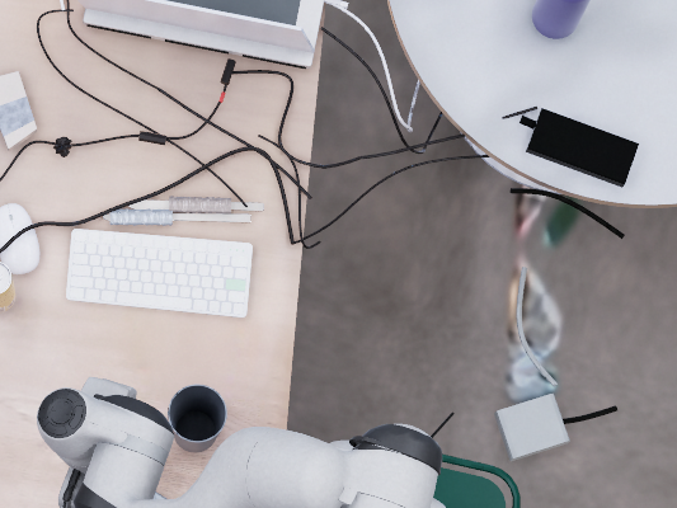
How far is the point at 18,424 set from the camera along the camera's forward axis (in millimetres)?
4410

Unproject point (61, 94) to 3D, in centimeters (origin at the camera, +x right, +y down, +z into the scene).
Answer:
(-42.8, -24.6, 452.8)

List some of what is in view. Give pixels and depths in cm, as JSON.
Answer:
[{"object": "white computer mouse", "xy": [22, 253], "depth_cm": 444.7}, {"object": "white keyboard", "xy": [217, 286], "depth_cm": 446.9}, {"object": "small white box", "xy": [14, 118], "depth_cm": 449.5}, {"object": "dark gray cup", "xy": [187, 421], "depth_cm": 442.3}]

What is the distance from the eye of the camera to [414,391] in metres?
5.22

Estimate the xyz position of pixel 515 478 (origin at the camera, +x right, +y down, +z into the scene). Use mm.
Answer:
(313, 397, 5193)

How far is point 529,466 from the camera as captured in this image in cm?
519.9

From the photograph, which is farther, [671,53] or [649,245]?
[649,245]

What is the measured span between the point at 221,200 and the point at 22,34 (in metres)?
0.41

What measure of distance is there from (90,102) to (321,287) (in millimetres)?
853

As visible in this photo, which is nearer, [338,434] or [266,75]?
[266,75]

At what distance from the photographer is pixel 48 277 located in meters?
4.46

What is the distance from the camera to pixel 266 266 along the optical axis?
176.76 inches

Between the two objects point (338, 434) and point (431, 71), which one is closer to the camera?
point (431, 71)

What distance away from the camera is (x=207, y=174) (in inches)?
177.78

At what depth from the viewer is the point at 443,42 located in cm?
458.3

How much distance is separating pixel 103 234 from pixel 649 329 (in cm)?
122.7

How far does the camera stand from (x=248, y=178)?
14.825 ft

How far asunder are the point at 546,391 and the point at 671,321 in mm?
262
